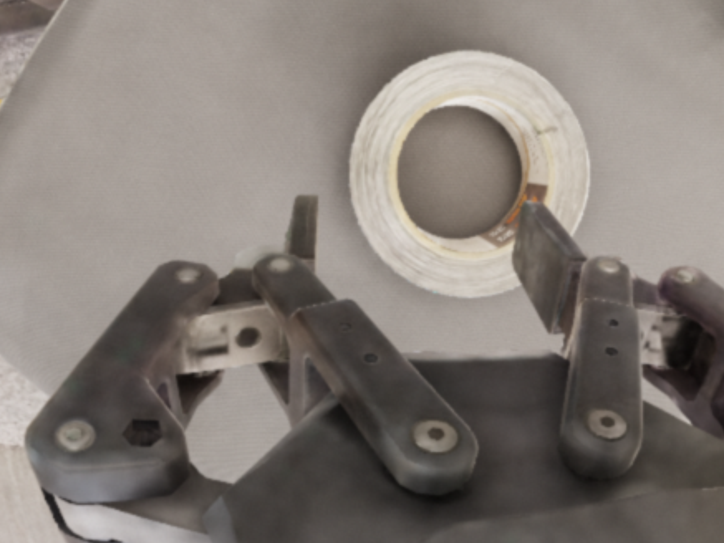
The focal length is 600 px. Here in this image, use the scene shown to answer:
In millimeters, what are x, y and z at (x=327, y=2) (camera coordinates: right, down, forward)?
(-19, -148, 306)

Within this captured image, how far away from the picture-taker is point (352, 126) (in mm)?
322

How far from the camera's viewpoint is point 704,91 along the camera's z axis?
321mm

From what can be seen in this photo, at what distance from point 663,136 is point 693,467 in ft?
0.983

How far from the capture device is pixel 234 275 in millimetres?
129

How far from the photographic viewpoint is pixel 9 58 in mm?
994

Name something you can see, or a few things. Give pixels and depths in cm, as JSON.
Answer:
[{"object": "tape", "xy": [448, 264], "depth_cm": 29.1}]

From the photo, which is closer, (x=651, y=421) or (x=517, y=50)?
(x=651, y=421)

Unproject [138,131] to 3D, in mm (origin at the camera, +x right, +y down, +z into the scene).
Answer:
(-127, -76, 315)

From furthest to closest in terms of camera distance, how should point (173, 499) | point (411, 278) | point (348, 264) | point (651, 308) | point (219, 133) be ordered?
point (348, 264) → point (219, 133) → point (411, 278) → point (651, 308) → point (173, 499)

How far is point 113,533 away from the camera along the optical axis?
80 millimetres

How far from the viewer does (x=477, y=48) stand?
317 millimetres

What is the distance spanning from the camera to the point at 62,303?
0.338m

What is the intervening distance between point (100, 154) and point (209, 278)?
0.793 feet

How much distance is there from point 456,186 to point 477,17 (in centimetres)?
9.8

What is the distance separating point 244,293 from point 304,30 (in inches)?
9.08

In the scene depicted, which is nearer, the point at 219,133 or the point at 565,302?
the point at 565,302

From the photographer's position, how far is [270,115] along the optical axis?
0.317 m
